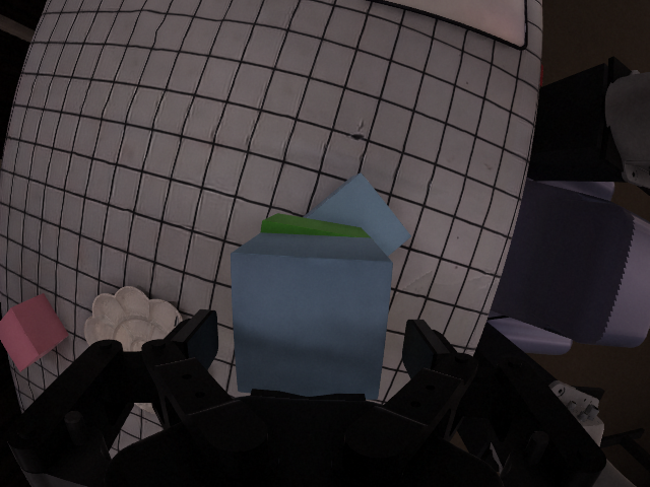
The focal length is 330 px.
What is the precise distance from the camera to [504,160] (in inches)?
13.29

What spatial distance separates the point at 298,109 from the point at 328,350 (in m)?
0.26

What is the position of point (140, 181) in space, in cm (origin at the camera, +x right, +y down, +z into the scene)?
(-20.5, -7.0, 33.0)

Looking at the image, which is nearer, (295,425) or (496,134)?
(295,425)

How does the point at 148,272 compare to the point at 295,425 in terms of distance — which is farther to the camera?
the point at 148,272

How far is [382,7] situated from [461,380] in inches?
14.87

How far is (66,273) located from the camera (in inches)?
13.56

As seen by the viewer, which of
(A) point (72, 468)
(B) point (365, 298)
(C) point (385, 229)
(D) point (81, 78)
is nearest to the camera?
(A) point (72, 468)

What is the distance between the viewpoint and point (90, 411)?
0.219 feet

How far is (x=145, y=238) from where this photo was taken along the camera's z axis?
340 millimetres

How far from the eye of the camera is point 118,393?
0.292ft

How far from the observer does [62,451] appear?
4.9 cm

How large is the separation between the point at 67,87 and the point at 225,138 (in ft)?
0.80

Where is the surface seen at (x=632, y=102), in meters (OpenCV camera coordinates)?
(0.401, -0.184, 0.278)

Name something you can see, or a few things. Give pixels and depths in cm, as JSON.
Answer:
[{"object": "pink cube", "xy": [41, 327], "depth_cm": 31.6}, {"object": "blue cube", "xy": [288, 302], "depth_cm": 14.3}, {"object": "green cube", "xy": [268, 224], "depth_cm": 20.6}]

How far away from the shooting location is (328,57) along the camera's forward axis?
316mm

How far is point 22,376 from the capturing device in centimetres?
36.6

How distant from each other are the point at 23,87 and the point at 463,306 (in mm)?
660
